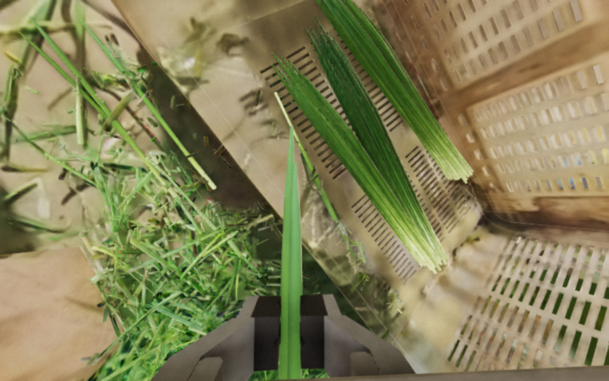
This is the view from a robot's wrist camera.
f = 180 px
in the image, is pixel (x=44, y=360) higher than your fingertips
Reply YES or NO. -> NO
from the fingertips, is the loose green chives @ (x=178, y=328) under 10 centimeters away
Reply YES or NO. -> NO
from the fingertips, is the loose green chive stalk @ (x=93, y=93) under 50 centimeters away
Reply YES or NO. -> YES
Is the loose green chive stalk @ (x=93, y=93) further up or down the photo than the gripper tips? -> up
